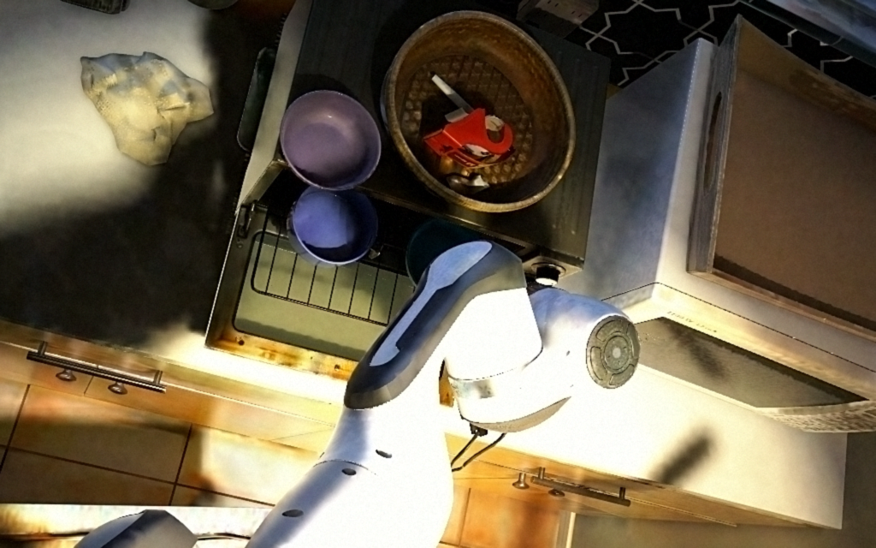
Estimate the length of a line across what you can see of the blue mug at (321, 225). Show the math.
Real size ≈ 11.2 cm
Edge pixels: (287, 233), (376, 214)
Size in the image = √((376 − 287)² + (233 − 214)²) = 91 px
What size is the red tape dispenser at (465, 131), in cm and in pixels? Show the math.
Real size ≈ 8.5 cm
Edge pixels: (447, 113), (496, 163)
Size in the image = √((496 − 447)² + (163 − 113)²) = 70 px
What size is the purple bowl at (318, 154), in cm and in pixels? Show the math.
Real size ≈ 11.7 cm
Edge pixels: (279, 140), (380, 140)
Size in the image = 380 − 279 = 101 px
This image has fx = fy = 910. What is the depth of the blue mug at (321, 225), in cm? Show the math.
Distance from the camera = focal length × real size / size in the image = 910 × 11.2 / 91 = 112.0 cm
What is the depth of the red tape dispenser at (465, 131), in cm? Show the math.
Distance from the camera = focal length × real size / size in the image = 910 × 8.5 / 70 = 110.5 cm
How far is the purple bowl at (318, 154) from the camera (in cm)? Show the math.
Distance from the camera = focal length × real size / size in the image = 910 × 11.7 / 101 = 105.4 cm
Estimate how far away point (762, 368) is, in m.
1.267
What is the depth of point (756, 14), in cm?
131.9
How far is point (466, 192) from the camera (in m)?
1.108
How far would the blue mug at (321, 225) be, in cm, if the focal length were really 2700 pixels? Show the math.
Distance from the camera = focal length × real size / size in the image = 2700 × 11.2 / 91 = 332.3 cm
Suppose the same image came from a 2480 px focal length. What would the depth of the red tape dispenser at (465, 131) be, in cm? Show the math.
Distance from the camera = focal length × real size / size in the image = 2480 × 8.5 / 70 = 301.1 cm
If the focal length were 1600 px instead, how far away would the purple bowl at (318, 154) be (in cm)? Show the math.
Distance from the camera = focal length × real size / size in the image = 1600 × 11.7 / 101 = 185.3 cm
